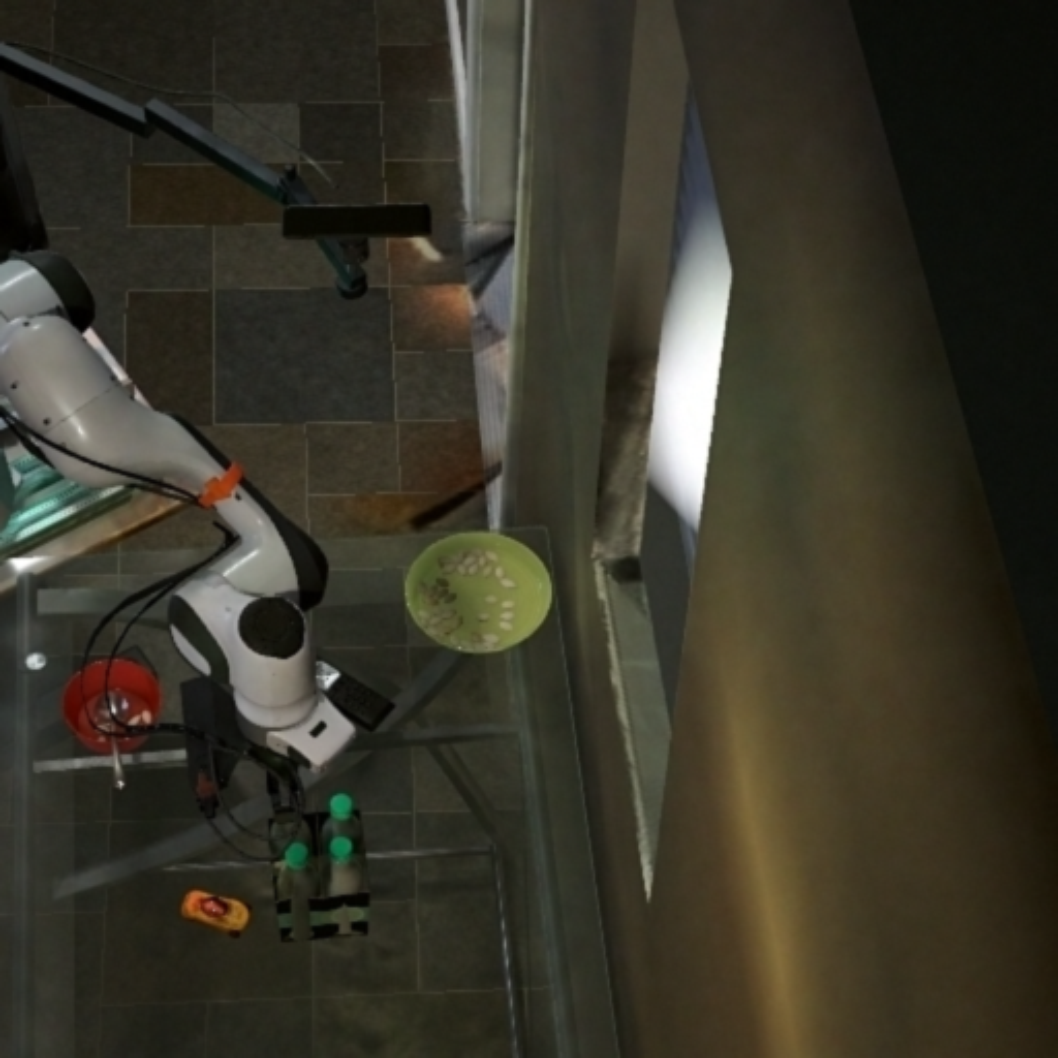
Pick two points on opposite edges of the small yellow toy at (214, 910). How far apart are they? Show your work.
Actual size ~ 8.0 cm
Endpoints: (184, 899), (247, 923)
Size in the image = sqrt((247 - 184)**2 + (923 - 899)**2) = 67 px
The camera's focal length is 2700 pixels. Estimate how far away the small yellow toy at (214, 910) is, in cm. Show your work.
Distance = focal length * actual size / size in the image = 2700 * 8.0 / 67 = 322.4 cm
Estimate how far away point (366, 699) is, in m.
3.31
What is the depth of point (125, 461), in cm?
281.5
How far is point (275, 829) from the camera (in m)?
3.09
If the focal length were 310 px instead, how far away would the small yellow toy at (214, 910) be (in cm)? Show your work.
Distance = focal length * actual size / size in the image = 310 * 8.0 / 67 = 37.0 cm
